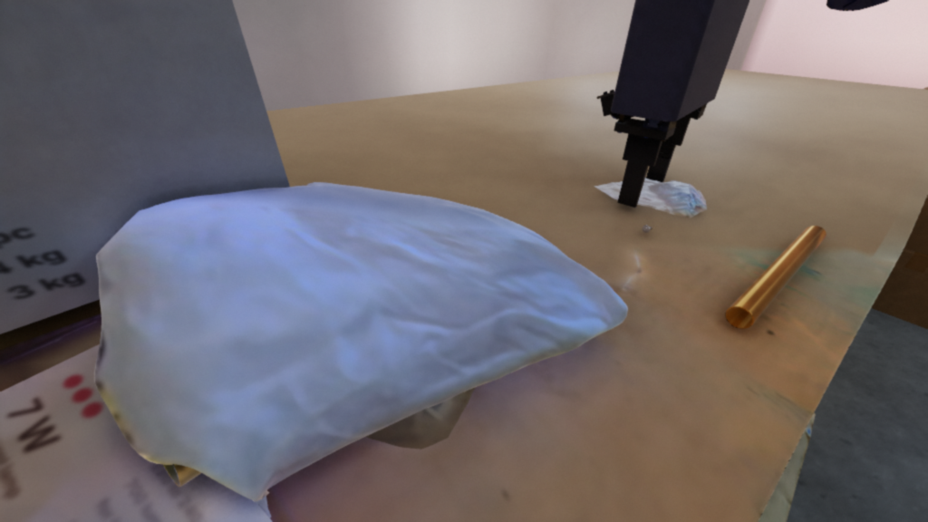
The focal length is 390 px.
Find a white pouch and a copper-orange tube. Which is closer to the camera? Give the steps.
White pouch: pixel (235, 342), depth ~ 9.9 cm
Copper-orange tube: pixel (766, 285), depth ~ 21.9 cm
Compare the depths: 9.9 < 21.9
Answer: white pouch
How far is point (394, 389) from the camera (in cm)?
11.4
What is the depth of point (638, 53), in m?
0.260
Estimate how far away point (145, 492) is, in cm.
9.3
